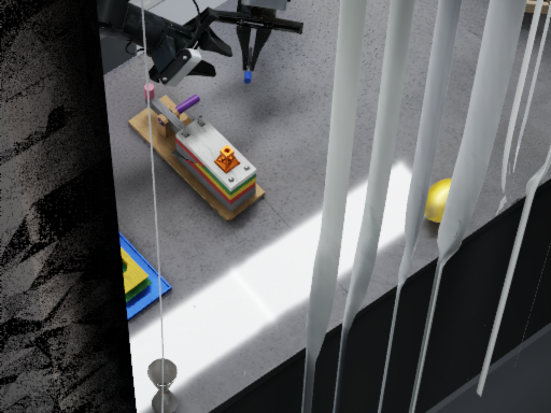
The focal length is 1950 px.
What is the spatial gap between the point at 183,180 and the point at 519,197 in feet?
1.86

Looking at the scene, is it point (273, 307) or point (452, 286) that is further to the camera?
point (452, 286)

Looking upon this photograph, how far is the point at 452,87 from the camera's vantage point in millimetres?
3397

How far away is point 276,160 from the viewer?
331.3 centimetres

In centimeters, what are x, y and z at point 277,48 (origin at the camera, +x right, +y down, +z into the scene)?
(0.3, -27.8, 343.1)

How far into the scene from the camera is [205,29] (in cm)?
312.4

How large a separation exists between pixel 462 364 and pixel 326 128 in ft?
2.25

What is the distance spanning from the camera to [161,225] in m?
3.24

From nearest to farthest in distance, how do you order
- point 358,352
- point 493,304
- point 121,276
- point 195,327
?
1. point 121,276
2. point 195,327
3. point 358,352
4. point 493,304

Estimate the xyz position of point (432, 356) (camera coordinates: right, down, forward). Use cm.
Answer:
(29.2, 28.0, 363.6)

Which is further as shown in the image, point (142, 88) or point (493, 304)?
point (493, 304)

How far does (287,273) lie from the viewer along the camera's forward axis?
3.20m

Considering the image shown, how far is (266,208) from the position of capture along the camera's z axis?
3265 mm

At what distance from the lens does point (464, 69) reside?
3417mm

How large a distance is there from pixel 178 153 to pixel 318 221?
0.27 m

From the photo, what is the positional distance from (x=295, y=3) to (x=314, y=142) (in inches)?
11.62

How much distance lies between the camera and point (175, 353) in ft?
10.25
